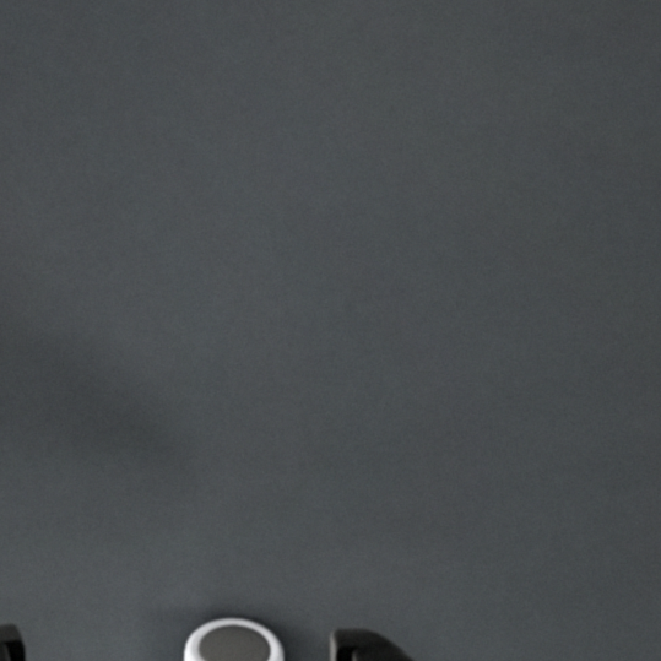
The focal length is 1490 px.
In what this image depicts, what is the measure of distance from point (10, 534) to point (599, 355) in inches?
3.55

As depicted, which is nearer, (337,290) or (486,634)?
(337,290)

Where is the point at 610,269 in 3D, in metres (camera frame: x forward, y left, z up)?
(0.186, -0.034, 0.007)

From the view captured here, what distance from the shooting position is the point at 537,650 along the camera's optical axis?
216 millimetres

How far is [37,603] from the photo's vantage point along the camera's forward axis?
225mm

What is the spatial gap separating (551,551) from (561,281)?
42mm

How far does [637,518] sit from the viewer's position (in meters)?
0.203

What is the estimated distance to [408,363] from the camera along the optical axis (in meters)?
0.196

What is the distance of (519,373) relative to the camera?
7.67 inches

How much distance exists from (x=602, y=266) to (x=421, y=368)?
0.027m

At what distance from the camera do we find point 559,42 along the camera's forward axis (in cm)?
17.3

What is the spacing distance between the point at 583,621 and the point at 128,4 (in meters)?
0.106

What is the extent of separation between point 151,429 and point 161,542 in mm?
20

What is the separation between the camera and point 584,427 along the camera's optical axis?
19.7cm

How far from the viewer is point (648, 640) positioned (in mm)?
213

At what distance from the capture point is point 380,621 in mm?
218

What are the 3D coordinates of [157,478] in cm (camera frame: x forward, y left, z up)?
(21.1, 2.5, -2.1)

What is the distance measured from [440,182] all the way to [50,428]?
67 millimetres

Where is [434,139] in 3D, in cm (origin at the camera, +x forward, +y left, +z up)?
(18.1, -1.2, 2.3)
